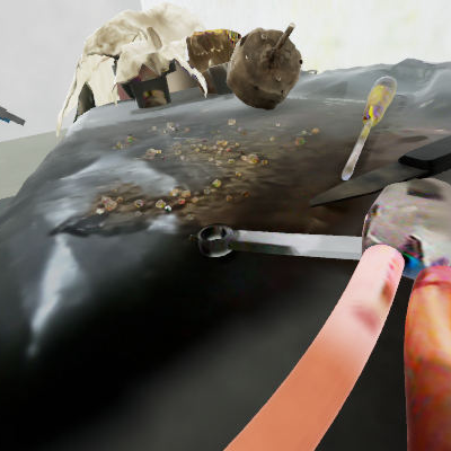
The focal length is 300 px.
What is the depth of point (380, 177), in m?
0.18
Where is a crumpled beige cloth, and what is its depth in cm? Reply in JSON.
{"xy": [147, 45], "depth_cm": 50.3}
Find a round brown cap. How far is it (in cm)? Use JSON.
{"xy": [267, 85], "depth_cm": 35.2}
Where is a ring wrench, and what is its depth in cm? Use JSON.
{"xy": [244, 242], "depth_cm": 14.3}
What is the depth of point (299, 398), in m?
0.07
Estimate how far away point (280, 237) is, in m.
0.14
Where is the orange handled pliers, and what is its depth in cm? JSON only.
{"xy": [438, 410], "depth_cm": 6.5}
